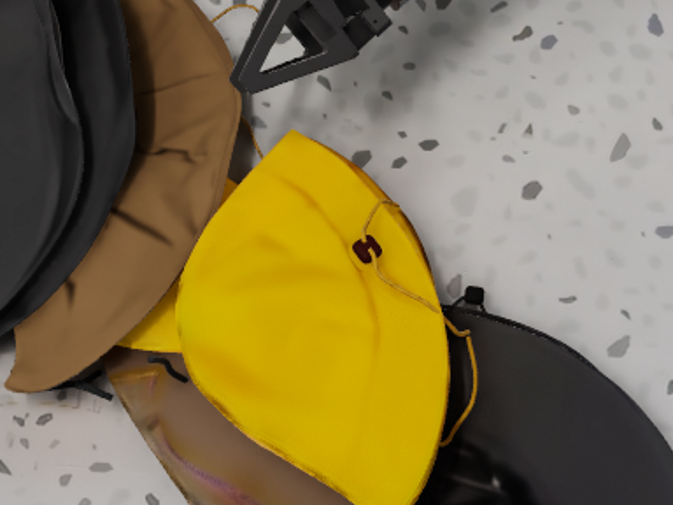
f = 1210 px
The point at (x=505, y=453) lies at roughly 87.4cm from the camera.
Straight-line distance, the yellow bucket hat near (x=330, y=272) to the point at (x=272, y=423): 11.7cm.
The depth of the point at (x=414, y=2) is 103.6cm.
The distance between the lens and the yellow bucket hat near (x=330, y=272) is 86.5cm.
